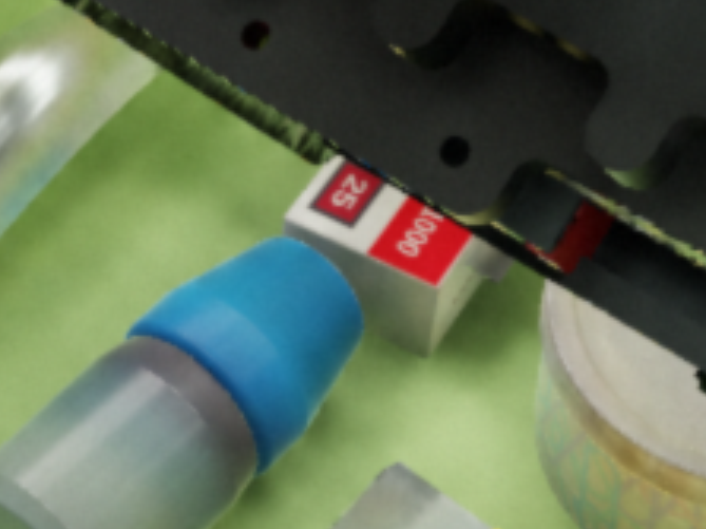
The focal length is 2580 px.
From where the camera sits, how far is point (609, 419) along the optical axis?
34.5 centimetres

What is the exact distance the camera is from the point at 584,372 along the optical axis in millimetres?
350

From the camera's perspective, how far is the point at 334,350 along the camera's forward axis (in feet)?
1.202

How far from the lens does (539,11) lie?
0.192 metres

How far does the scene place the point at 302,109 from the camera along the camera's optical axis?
204 millimetres

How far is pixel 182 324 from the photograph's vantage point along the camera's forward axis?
0.358 m

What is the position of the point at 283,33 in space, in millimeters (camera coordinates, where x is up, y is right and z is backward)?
(18, -6, -206)

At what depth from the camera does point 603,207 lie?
0.658 ft

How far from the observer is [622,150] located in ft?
0.616

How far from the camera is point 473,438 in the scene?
0.382 metres

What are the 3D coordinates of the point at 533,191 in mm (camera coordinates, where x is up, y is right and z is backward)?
(6, 14, -201)

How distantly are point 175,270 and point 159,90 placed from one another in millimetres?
37

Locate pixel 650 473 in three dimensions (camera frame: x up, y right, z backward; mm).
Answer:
(-28, 40, -345)
